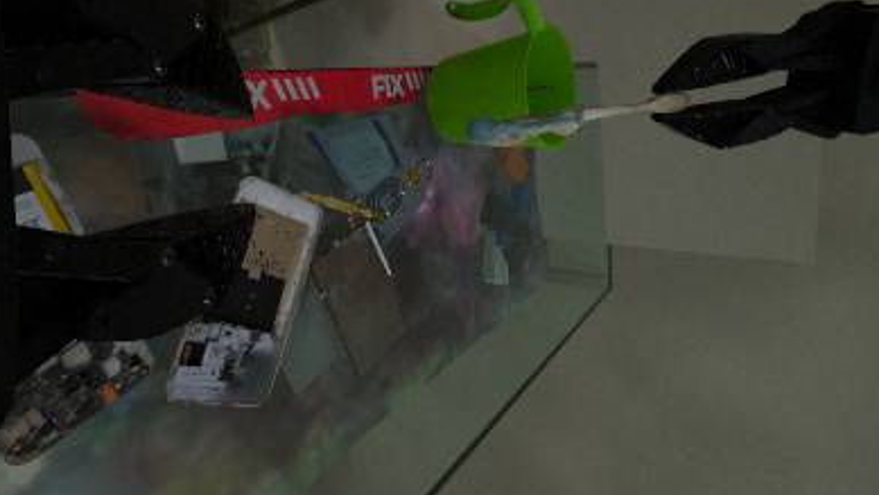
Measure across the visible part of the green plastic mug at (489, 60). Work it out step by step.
True size: about 14.1 cm
Edges: (427, 82), (564, 36)
Size in pixels = sqrt((564 - 427)^2 + (82 - 36)^2) = 145 px
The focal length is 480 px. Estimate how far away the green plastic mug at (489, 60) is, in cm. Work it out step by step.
Depth = focal length * true size / size in pixels = 480 * 14.1 / 145 = 46.7 cm
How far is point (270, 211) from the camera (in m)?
0.359
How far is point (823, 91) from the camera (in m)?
0.321
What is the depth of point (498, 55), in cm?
44.1
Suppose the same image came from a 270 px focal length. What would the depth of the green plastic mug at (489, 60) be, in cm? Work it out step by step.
Depth = focal length * true size / size in pixels = 270 * 14.1 / 145 = 26.3 cm
